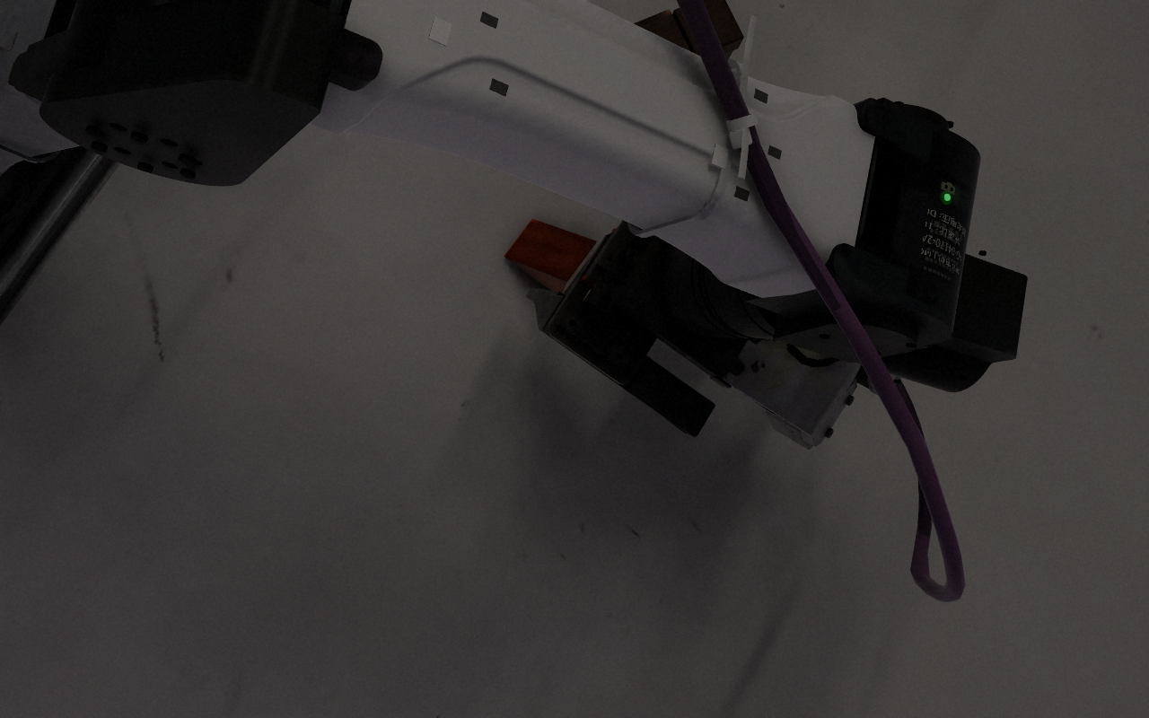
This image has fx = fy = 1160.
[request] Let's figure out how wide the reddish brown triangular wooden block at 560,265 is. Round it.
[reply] 4 centimetres
